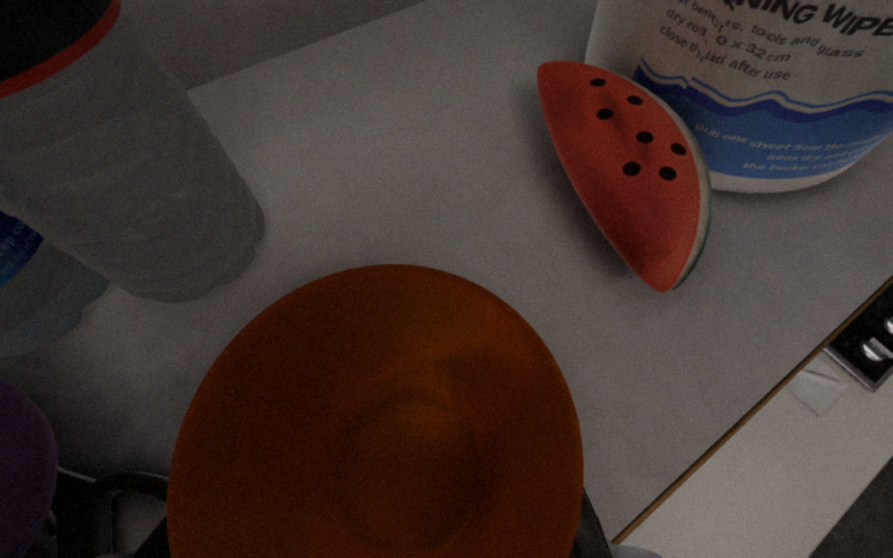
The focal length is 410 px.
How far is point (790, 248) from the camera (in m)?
0.20
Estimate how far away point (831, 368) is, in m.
0.69
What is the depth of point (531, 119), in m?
0.24
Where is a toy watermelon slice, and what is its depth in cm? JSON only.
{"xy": [664, 241], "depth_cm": 14.9}
